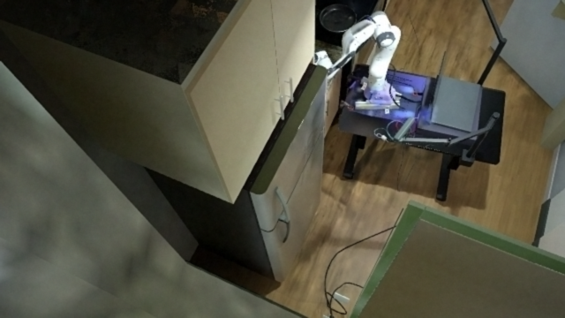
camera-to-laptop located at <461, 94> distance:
3.08 metres
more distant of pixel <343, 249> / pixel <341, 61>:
pixel <343, 249>
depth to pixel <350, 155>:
3.83 metres
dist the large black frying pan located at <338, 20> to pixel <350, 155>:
1.12 metres
